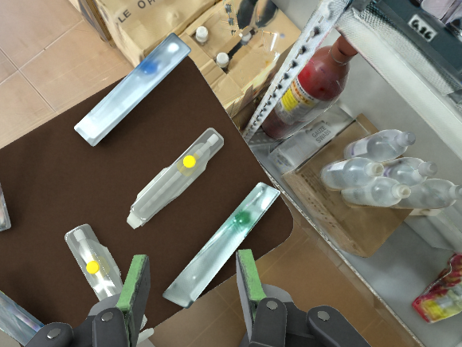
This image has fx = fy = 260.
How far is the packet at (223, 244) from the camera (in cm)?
24.1
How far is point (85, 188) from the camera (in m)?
0.266
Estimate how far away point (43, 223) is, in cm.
26.3
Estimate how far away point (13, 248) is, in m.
0.260
